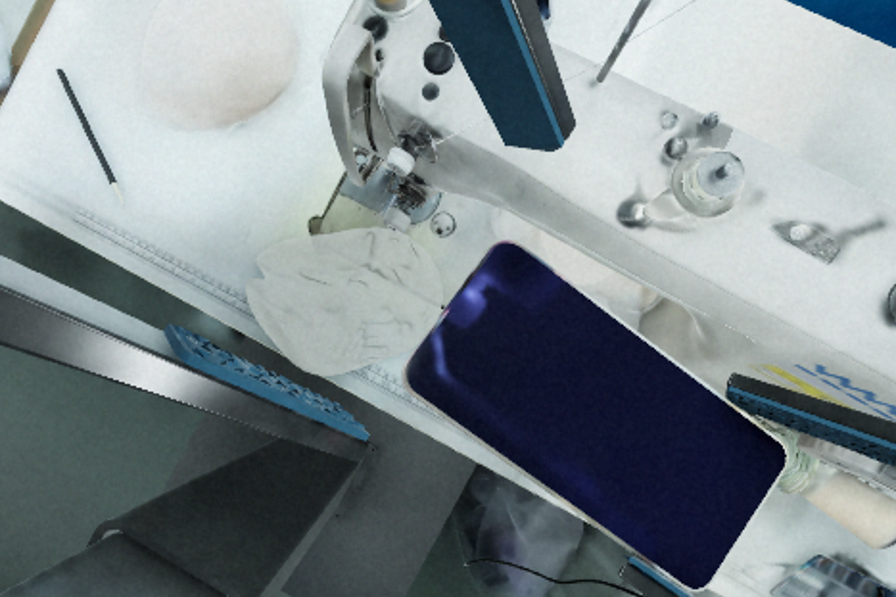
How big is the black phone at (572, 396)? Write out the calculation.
True size ≈ 15.8 cm
Endpoints: (446, 305), (749, 524)
Apparent size = √((749 − 446)² + (524 − 305)²) = 374 px
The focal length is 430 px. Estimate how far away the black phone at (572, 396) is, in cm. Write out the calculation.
Distance = focal length × true size / apparent size = 430 × 15.8 / 374 = 18.2 cm
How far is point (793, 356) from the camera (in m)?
0.241
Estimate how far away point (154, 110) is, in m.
0.460
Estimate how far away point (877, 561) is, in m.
0.408
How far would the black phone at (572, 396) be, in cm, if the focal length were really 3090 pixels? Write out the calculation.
Distance = focal length × true size / apparent size = 3090 × 15.8 / 374 = 130.5 cm
